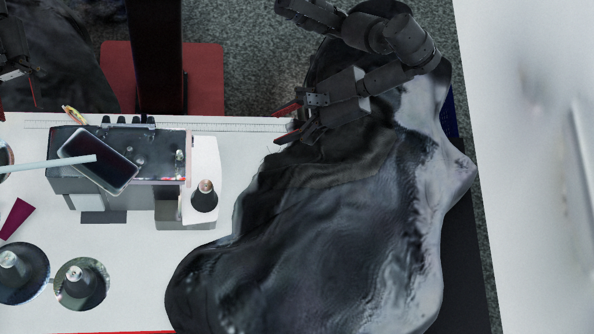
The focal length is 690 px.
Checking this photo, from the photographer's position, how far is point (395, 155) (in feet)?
5.453

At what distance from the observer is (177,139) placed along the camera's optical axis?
1.534 m

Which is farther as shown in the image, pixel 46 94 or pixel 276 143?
pixel 46 94

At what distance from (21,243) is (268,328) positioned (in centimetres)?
55.3

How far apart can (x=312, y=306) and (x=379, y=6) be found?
37.80 inches

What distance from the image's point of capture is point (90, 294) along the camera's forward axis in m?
1.462

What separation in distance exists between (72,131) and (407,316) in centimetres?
83.7

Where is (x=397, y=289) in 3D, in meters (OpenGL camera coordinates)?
(0.222, -0.272, -1.534)

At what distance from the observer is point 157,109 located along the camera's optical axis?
2562mm

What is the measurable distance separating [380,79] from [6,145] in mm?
830

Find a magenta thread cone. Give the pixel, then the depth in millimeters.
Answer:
(19, 209), 1629 millimeters

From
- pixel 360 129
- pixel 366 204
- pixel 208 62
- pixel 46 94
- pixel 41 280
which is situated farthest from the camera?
pixel 208 62

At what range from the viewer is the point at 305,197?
1640mm

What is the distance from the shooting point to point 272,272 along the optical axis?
1.522m

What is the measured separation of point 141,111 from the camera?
2580 mm

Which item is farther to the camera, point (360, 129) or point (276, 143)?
point (360, 129)

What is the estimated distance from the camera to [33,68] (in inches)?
60.29

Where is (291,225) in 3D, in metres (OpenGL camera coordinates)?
(-0.013, -0.134, -1.598)

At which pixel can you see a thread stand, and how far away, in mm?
[32,252], 1459 mm
